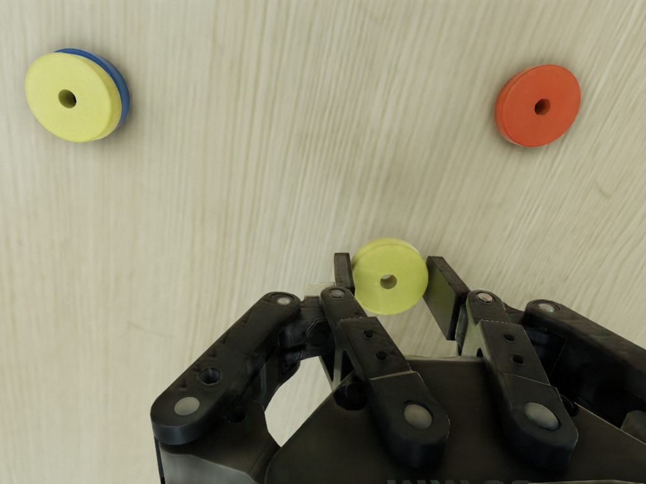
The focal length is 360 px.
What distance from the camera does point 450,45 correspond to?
16.8 centimetres

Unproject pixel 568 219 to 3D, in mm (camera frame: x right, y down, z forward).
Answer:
(137, -13, 201)

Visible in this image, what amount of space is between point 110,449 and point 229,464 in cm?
26.6

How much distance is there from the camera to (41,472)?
279 mm

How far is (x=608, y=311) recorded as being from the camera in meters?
0.223

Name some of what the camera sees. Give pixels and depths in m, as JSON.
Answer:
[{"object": "blue disc", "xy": [105, 65], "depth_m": 0.162}, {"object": "orange disc", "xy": [510, 101], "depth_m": 0.167}, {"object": "yellow disc", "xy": [367, 285], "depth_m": 0.163}]

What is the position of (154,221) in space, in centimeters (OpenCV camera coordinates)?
(-9.4, -1.1, 20.1)

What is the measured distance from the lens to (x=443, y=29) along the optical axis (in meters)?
0.165

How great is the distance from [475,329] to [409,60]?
5.07 inches

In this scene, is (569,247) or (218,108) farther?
(569,247)

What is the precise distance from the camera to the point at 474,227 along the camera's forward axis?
0.202 meters

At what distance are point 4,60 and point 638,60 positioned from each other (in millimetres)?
301

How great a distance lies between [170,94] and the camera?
0.576 feet

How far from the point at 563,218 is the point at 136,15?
23.9 cm

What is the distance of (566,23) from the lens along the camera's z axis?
165 mm

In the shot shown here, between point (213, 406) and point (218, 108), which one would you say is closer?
point (213, 406)

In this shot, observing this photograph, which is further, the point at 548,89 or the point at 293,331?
the point at 548,89

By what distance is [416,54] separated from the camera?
0.169 meters
